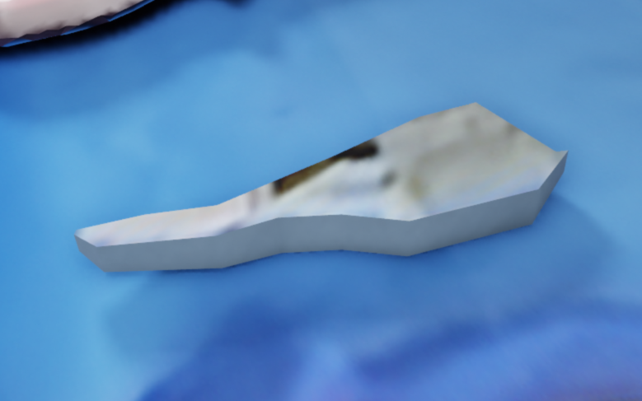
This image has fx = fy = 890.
The scene depth at the tapered metal scrap at <456, 165> is 20.8 centimeters.
The scene depth at the spot at pixel <306, 198> is 20.1 centimeters.
The scene depth at the spot at pixel <234, 255> is 20.0 centimeters.
The scene depth at the spot at pixel <399, 195> is 20.1 centimeters.
The scene depth at the spot at pixel <188, 240> is 19.4 centimeters.
The scene depth at the spot at pixel <222, 216> is 19.8 centimeters.
Seen from the camera, the spot at pixel <320, 219> lies at a depth of 19.8 centimeters.
